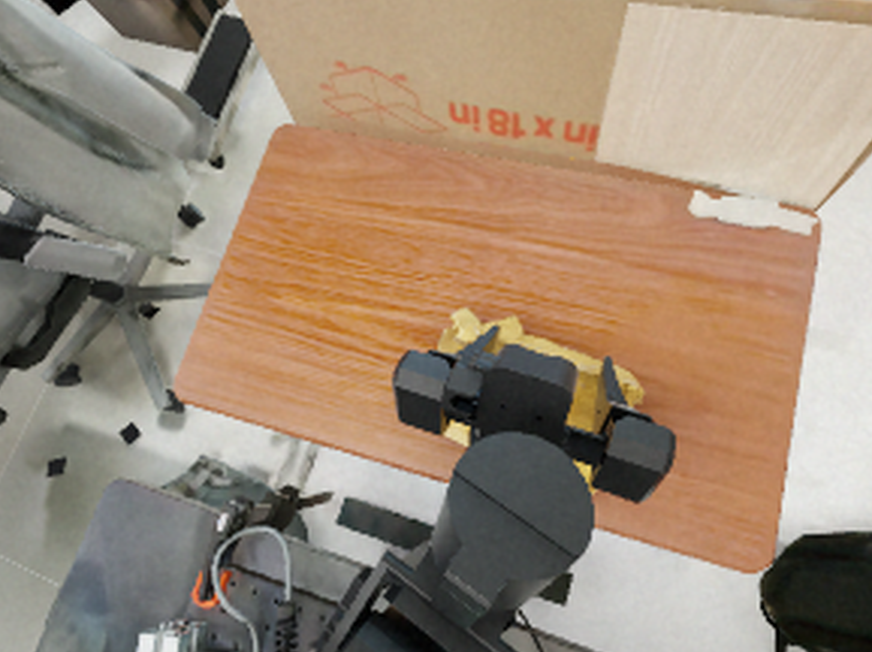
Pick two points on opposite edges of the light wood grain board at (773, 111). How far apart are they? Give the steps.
True size: about 15.3 cm
Opposite edges: (766, 198), (782, 18)
Apparent size = sqrt((782 - 766)^2 + (198 - 18)^2) = 181 px
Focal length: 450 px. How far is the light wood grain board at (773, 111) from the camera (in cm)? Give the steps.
Depth = focal length * true size / apparent size = 450 * 15.3 / 181 = 38.0 cm
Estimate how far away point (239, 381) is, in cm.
47.4
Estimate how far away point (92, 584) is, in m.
0.488
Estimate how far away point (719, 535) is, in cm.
38.4
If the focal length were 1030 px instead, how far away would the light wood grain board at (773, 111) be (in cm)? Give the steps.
Depth = focal length * true size / apparent size = 1030 * 15.3 / 181 = 87.1 cm
